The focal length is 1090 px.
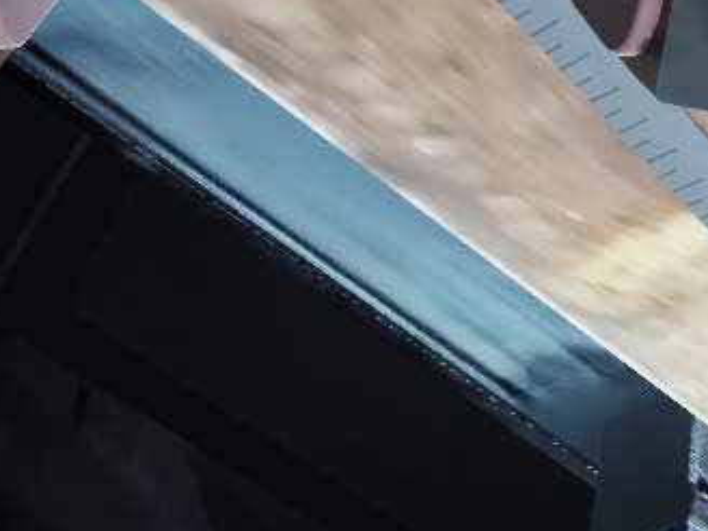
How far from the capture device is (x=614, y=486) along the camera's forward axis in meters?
0.36

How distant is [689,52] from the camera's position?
11.4 cm

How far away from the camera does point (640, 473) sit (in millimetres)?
357

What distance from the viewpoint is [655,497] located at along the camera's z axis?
0.34 m

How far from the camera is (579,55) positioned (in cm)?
21.9

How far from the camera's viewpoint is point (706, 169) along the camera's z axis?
23.3cm

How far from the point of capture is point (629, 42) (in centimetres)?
11.9

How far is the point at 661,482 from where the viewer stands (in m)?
0.35
